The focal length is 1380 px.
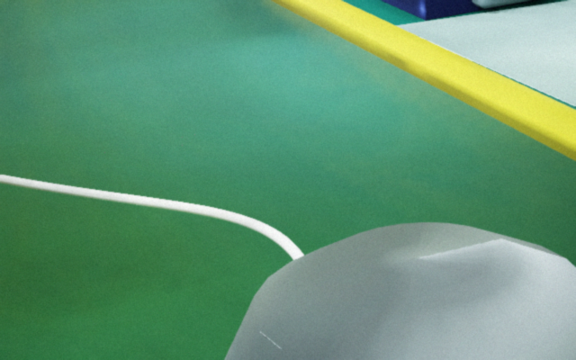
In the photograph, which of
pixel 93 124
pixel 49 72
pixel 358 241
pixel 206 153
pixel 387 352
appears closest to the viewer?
pixel 387 352

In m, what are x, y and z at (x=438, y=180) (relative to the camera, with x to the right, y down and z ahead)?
(0.082, 0.000, 0.757)

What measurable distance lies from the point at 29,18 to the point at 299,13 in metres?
0.247

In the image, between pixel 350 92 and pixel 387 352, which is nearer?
pixel 387 352

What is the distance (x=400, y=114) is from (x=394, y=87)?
0.061m

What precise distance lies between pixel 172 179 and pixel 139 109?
0.497ft

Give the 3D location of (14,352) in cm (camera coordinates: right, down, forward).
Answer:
(-11.9, 7.5, 60.4)

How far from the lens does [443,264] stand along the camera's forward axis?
0.348 m

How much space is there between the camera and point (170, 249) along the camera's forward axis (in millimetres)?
698

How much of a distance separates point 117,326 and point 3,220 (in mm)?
168

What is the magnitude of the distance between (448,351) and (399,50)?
68.7cm

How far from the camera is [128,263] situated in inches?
27.02

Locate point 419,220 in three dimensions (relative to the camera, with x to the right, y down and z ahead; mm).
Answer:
(67, 20, 705)

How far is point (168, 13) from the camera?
120.7 cm

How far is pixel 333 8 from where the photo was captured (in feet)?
3.716

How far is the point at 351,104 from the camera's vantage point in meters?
0.903

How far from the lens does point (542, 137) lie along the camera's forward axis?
0.808 meters

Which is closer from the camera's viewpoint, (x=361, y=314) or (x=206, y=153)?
(x=361, y=314)

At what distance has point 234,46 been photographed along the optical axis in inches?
42.35

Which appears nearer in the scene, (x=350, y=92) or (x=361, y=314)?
(x=361, y=314)

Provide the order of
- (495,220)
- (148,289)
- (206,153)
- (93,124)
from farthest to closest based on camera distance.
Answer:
1. (93,124)
2. (206,153)
3. (495,220)
4. (148,289)

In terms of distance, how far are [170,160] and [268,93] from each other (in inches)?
5.43

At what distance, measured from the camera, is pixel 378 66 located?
985 millimetres
